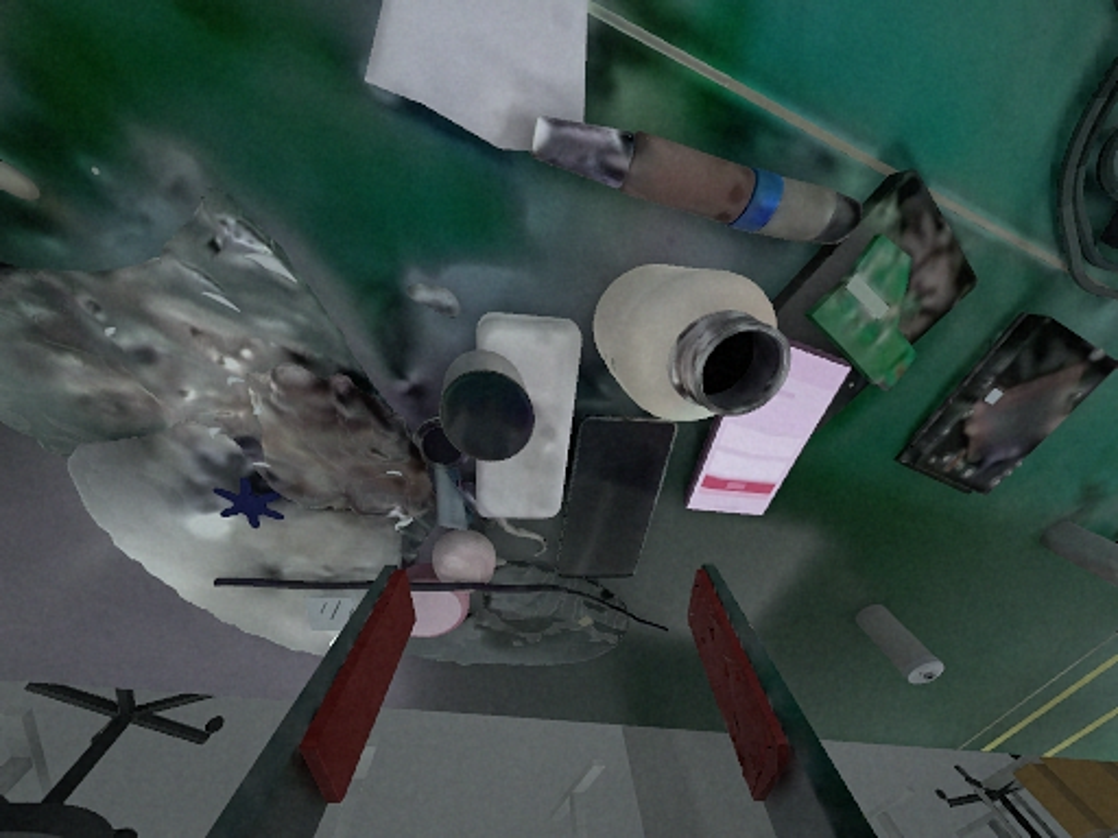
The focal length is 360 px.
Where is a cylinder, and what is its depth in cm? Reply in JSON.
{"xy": [494, 415], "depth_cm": 19.2}
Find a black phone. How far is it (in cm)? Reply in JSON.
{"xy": [621, 483], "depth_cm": 29.3}
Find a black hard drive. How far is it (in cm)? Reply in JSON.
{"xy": [931, 245], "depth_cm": 23.2}
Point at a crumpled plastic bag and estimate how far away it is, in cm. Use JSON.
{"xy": [267, 444], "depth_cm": 22.8}
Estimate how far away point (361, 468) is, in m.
0.239
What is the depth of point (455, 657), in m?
0.373
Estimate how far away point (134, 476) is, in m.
0.228
